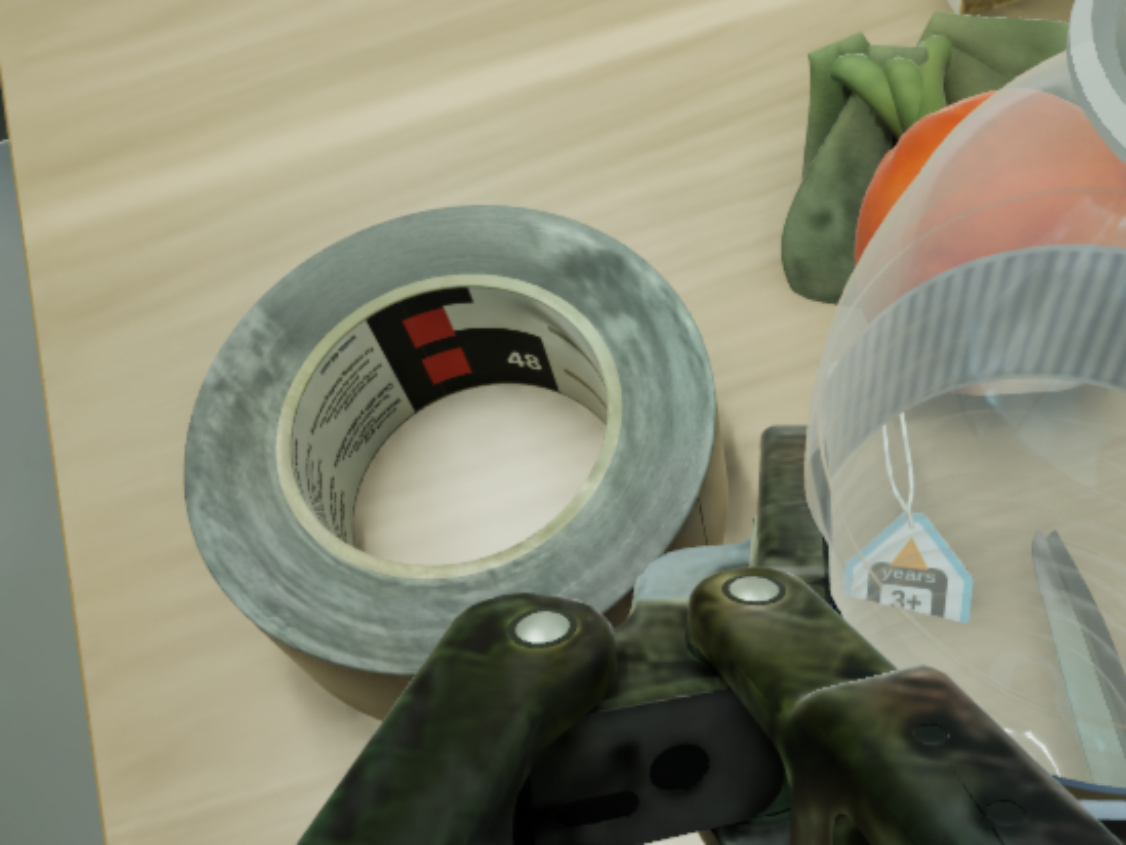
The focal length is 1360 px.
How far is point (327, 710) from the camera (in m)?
0.343
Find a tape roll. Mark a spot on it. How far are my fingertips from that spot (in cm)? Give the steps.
Where the fingertips would meet: pixel (1058, 478), depth ≈ 17.0 cm
Tape roll: pixel (519, 320), depth ≈ 35.5 cm
Forward = object depth - fingertip depth = 35.5 - 17.0 = 18.5 cm
Right of the fingertips ≈ -9.8 cm
Down from the fingertips ≈ -3.4 cm
Straight-line distance = √(forward² + right² + down²) = √(18.5² + (-9.8)² + (-3.4)²) = 21.2 cm
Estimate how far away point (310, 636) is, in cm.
30.0
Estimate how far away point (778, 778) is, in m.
0.122
